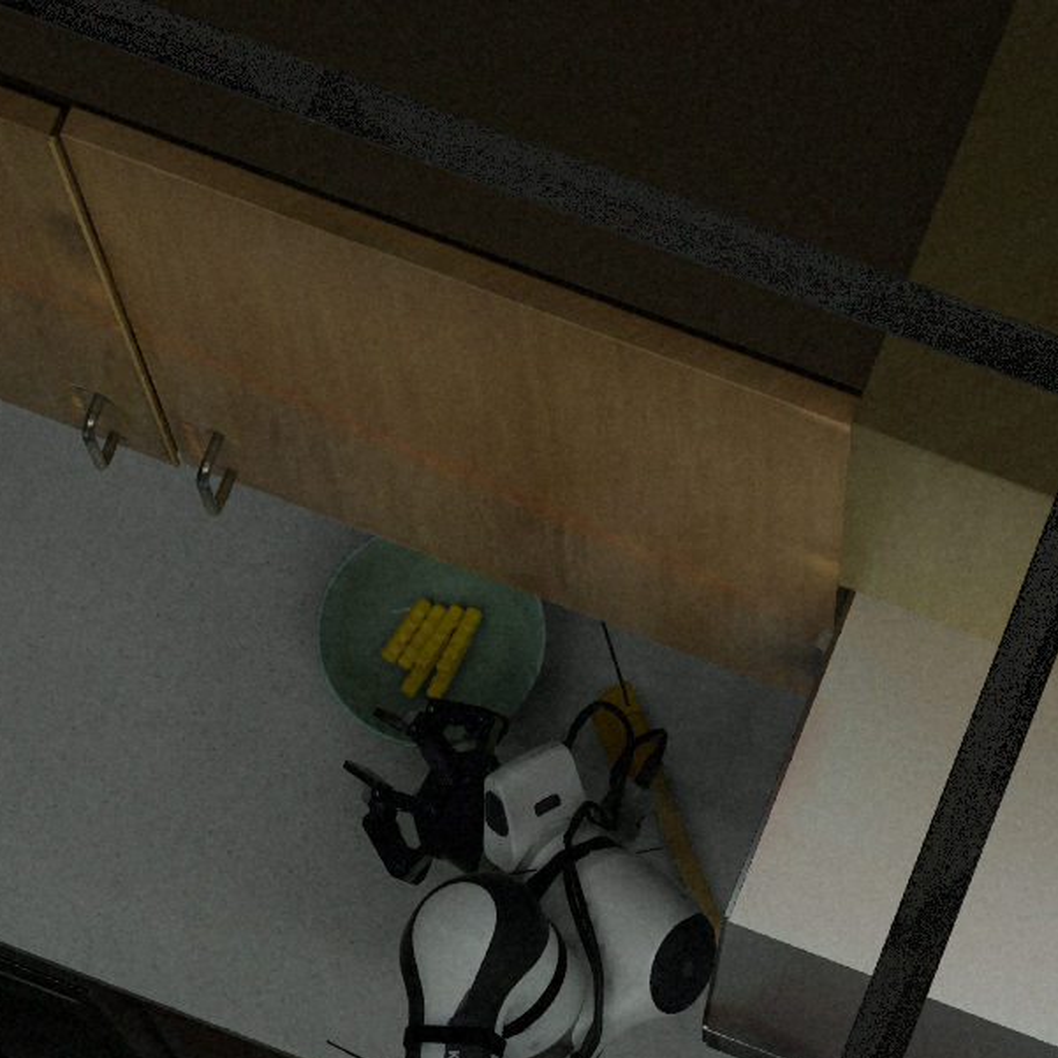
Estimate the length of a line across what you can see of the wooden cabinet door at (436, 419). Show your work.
Actual size ≈ 44.9 cm
Endpoints: (123, 304), (839, 568)
Size in the image = √((839 − 123)² + (568 − 304)²) = 763 px
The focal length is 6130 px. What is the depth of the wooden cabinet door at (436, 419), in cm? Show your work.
Depth = focal length × actual size / size in the image = 6130 × 44.9 / 763 = 360.7 cm
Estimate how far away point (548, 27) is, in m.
3.258
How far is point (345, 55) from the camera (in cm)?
326.1
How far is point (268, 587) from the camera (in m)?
4.493
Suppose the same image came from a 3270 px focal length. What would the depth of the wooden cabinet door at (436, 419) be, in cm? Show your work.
Depth = focal length × actual size / size in the image = 3270 × 44.9 / 763 = 192.4 cm
